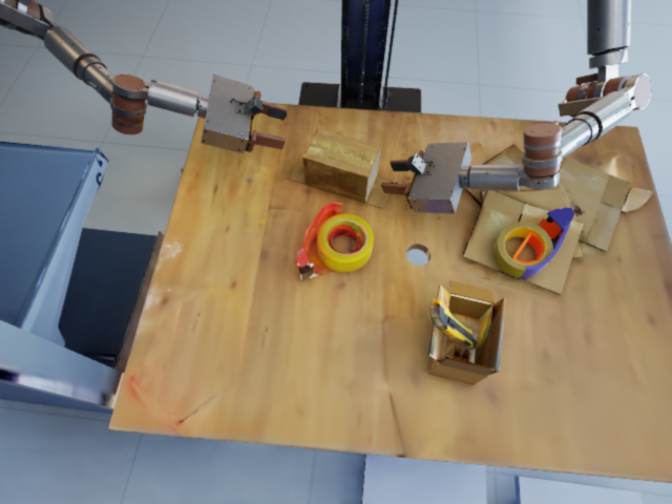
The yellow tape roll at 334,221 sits 87cm from the camera.
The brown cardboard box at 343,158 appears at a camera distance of 88cm.
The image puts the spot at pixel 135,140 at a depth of 205cm.
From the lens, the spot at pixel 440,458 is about 72cm away.
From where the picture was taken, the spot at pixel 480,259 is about 87cm away.
